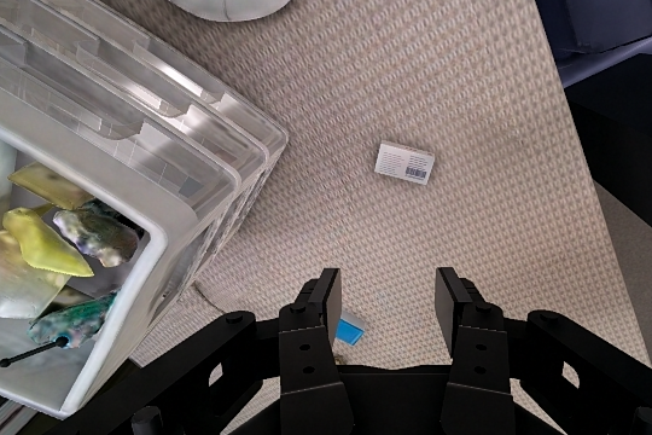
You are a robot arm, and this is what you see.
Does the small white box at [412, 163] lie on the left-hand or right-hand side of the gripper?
Right.
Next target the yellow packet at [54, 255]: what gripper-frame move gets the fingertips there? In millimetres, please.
Left by 169 mm; up by 7 mm; forward by 28 mm.
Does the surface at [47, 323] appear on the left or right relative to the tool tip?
Left.
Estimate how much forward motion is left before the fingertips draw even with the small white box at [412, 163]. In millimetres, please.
224 mm.
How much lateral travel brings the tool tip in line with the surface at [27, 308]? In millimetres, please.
Left by 186 mm.
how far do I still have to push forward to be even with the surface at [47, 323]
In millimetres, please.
33 mm.
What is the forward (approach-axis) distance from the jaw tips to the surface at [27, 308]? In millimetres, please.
23 mm.
